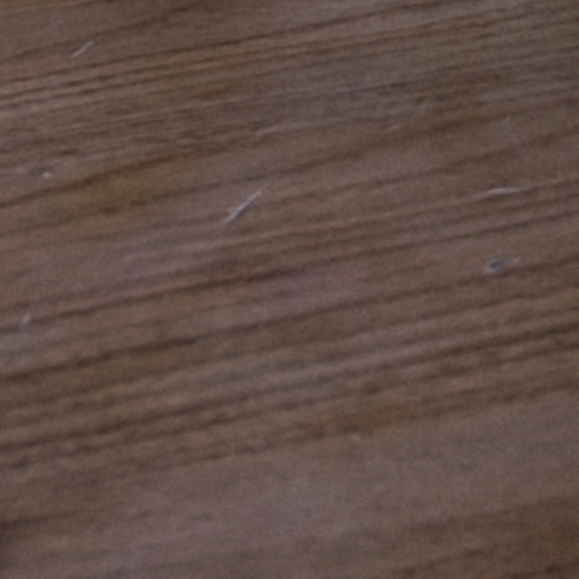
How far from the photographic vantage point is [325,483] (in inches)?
7.18

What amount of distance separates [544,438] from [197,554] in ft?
0.232

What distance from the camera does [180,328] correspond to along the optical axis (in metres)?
0.209

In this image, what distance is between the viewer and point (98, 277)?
8.67 inches

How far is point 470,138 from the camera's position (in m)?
0.238

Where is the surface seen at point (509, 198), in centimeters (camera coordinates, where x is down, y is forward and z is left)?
(-2.2, 22.4, -5.5)

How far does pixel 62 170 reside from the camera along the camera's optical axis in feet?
0.803

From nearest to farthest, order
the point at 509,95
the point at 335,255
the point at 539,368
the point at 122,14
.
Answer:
the point at 539,368
the point at 335,255
the point at 509,95
the point at 122,14

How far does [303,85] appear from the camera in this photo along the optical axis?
0.846ft

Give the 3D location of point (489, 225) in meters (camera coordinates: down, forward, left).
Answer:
(-0.015, 0.219, -0.048)

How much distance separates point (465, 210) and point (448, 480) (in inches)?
2.81

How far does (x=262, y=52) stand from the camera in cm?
26.9

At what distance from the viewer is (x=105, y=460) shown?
190mm

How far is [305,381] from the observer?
19.7 cm

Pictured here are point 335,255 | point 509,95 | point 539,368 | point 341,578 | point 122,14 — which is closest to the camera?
point 341,578

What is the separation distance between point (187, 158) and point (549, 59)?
10.7 centimetres

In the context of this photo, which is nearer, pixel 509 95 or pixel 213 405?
pixel 213 405

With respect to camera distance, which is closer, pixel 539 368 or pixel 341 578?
pixel 341 578

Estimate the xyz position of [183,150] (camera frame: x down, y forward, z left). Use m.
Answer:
(-0.038, 0.245, 0.029)

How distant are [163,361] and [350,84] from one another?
102 millimetres

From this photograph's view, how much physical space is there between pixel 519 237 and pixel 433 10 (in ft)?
0.311

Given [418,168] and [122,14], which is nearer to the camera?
[418,168]

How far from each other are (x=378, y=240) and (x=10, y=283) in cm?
8.9
